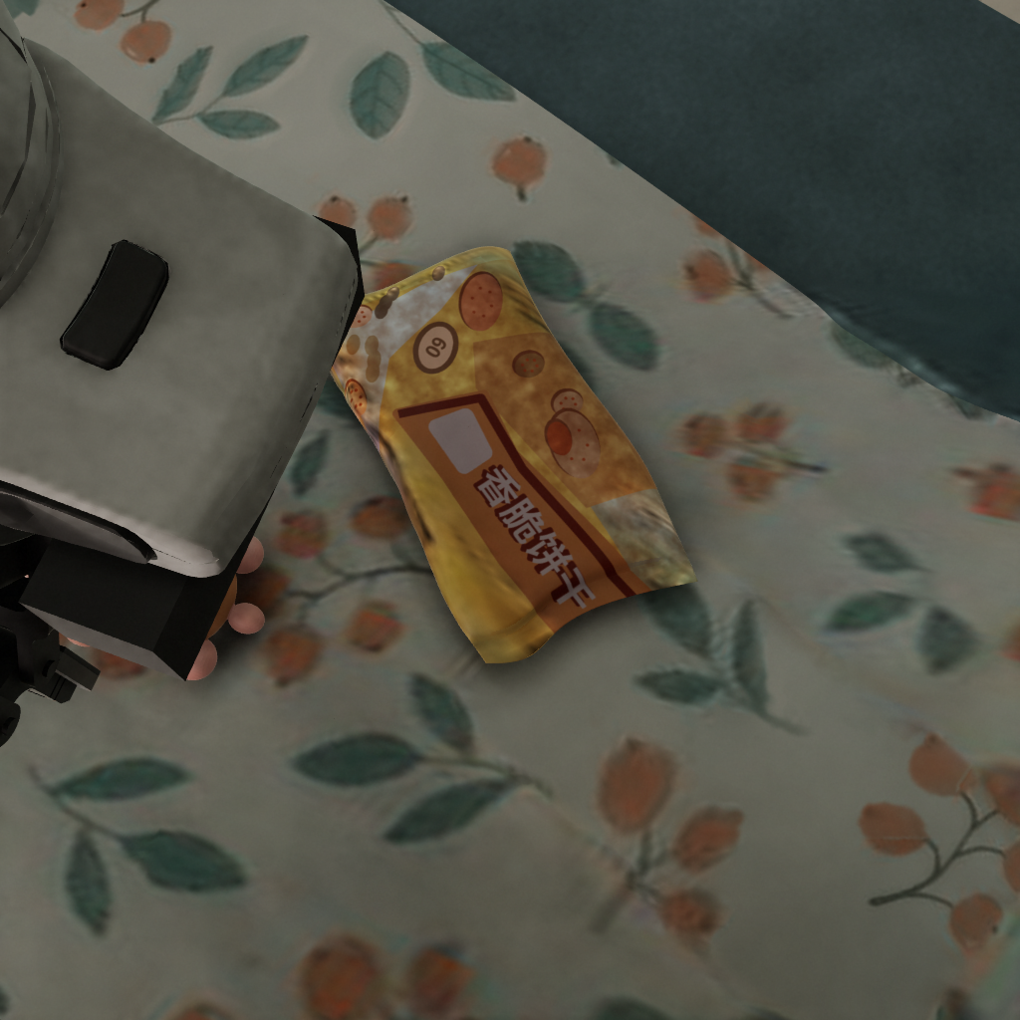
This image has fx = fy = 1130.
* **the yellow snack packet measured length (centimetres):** 15.1
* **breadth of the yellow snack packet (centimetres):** 8.6
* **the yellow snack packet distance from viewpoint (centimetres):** 42.8
